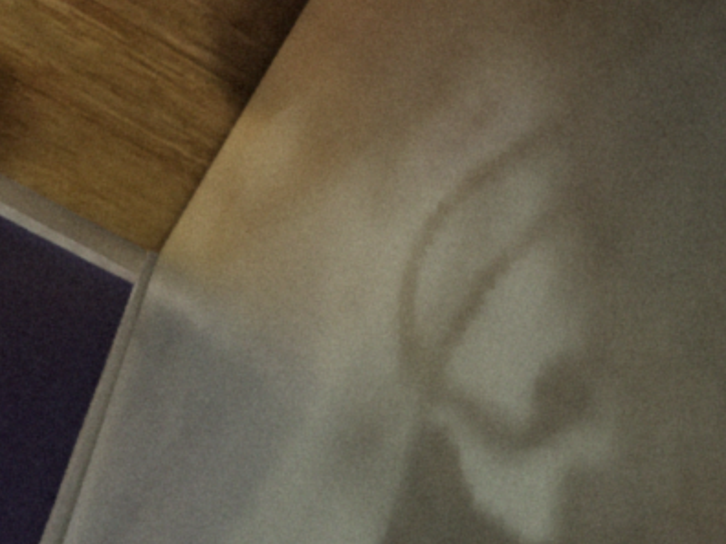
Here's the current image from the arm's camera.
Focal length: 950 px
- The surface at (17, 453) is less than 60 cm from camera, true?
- no
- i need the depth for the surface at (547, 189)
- ~26.4 cm
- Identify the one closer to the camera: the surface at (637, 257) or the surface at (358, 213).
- the surface at (637, 257)
